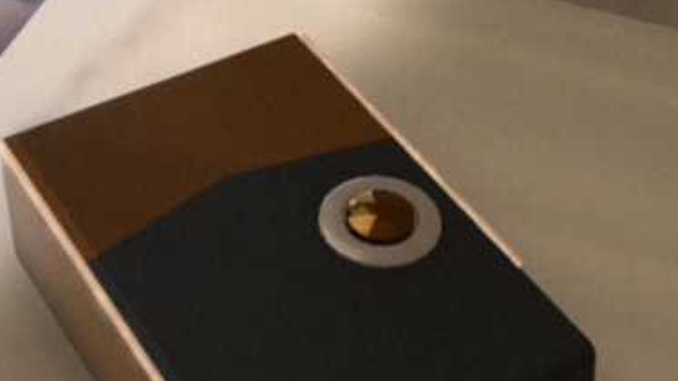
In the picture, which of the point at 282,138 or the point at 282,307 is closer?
the point at 282,307

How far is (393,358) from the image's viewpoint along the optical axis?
0.19 meters

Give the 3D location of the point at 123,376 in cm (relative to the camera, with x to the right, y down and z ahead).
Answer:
(-3.2, 2.7, 20.4)

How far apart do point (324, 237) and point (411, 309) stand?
1.8 cm

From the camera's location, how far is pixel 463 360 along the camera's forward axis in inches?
7.66

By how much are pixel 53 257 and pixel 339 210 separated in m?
0.04

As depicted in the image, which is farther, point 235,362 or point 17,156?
point 17,156

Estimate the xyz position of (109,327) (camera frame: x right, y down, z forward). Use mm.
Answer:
(-33, 20, 201)

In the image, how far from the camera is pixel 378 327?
0.20 metres

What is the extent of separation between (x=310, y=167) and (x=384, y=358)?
0.128 feet

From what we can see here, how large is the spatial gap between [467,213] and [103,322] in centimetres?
5.8

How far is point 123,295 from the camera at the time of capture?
0.654 feet

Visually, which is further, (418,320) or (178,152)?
(178,152)

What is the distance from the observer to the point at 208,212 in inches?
8.34

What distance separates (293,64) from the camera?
0.24 metres

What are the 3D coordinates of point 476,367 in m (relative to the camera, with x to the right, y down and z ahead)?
(0.019, 0.025, 0.194)

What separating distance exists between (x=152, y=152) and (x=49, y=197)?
1.8 cm

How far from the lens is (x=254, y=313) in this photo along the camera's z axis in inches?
7.81

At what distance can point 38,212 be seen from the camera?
0.21 meters

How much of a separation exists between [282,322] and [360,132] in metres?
0.04

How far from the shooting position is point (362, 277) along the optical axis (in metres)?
0.20
